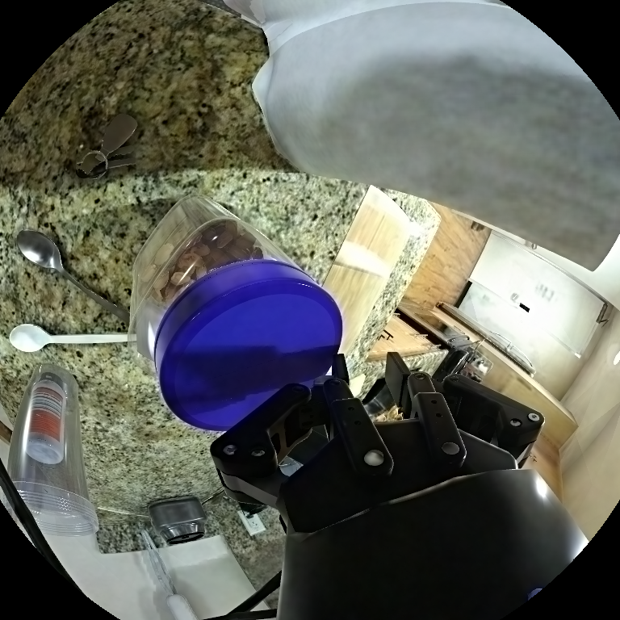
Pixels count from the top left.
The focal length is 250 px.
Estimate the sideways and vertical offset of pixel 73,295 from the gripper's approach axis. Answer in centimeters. 28.4 cm left; 4.9 cm up
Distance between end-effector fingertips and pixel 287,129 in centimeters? 21.0 cm
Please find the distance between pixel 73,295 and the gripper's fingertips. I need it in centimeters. 28.9 cm
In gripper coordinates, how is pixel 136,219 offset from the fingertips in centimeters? 20.5 cm left; 11.7 cm up; 3.7 cm forward
